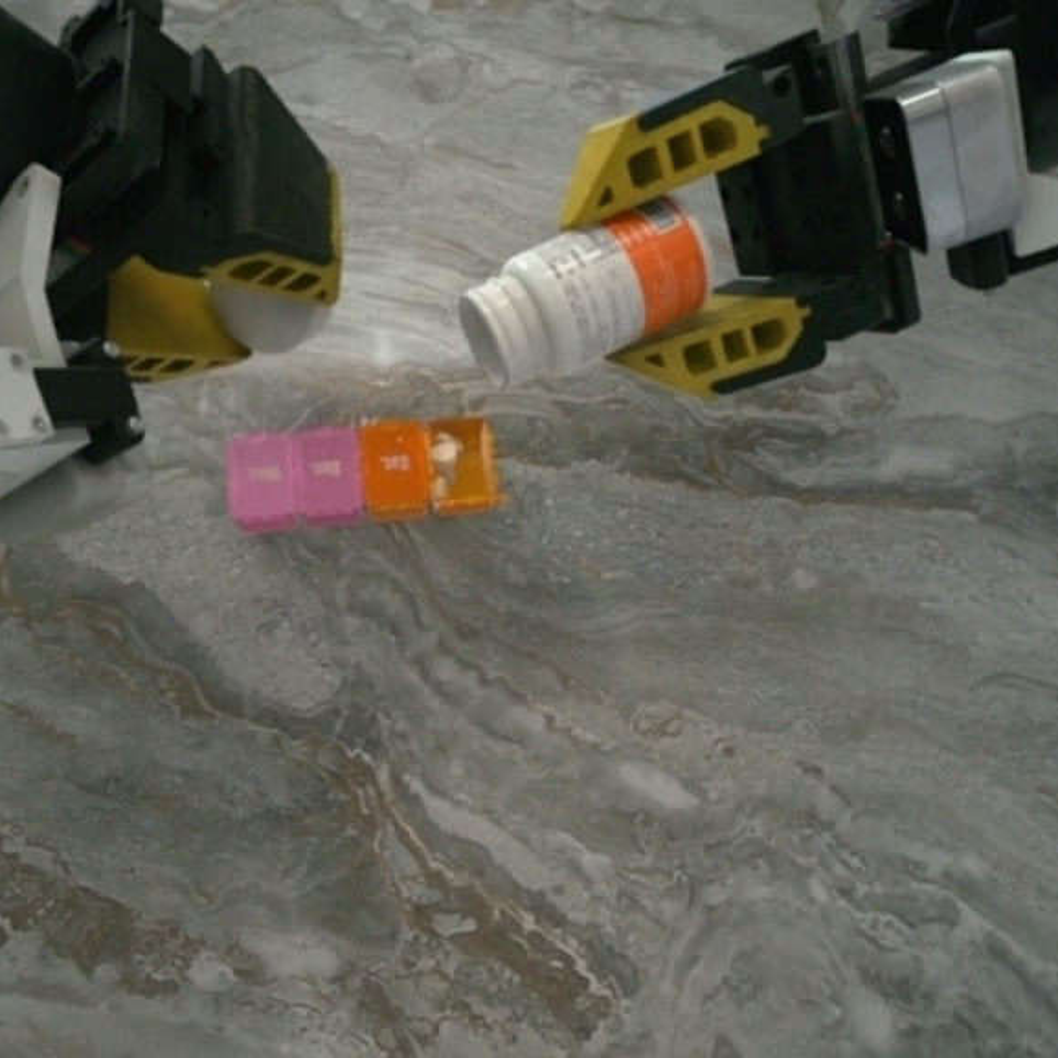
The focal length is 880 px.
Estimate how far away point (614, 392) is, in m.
0.416
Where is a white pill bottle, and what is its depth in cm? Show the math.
Location: (561, 281)
Endpoints: (470, 348), (705, 236)
Apparent span = sqrt((705 - 470)^2 + (348 - 236)^2) = 260 px
Physical span: about 8.6 cm
Distance from the camera = focal length * physical span / apparent span = 880 * 8.6 / 260 = 29.1 cm
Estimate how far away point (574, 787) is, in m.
0.354
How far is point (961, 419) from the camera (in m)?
0.410
